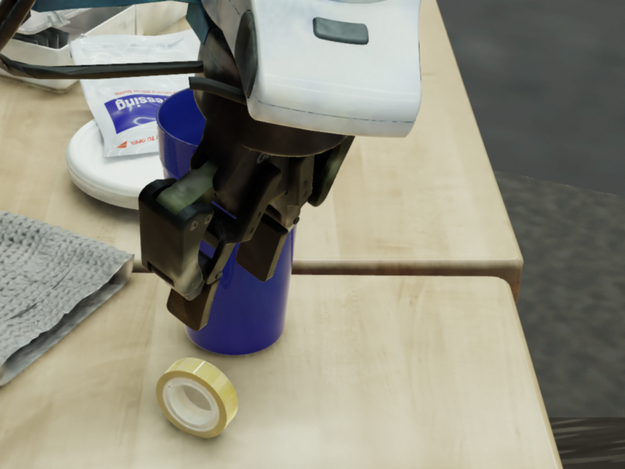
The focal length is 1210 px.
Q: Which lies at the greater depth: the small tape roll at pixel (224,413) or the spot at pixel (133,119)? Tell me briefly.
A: The more distant is the spot at pixel (133,119).
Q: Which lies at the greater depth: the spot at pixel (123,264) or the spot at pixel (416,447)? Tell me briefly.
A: The more distant is the spot at pixel (123,264).
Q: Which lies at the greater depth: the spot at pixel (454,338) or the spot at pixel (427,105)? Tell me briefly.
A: The more distant is the spot at pixel (427,105).
